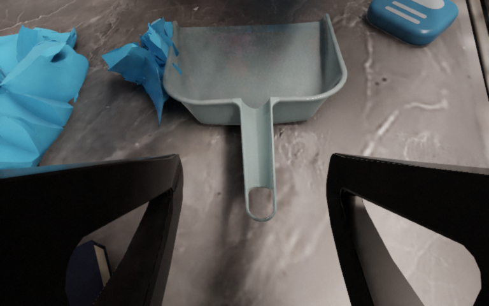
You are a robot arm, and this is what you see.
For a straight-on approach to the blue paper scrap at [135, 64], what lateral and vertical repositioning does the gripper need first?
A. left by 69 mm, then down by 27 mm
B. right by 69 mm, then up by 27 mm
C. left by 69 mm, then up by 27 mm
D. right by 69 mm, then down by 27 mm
C.
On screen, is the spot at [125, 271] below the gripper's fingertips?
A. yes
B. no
A.
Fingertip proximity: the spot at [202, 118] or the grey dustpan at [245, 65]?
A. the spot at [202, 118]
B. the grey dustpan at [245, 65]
A.
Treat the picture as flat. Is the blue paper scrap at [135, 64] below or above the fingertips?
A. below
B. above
B.
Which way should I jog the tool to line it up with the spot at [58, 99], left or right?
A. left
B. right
A.
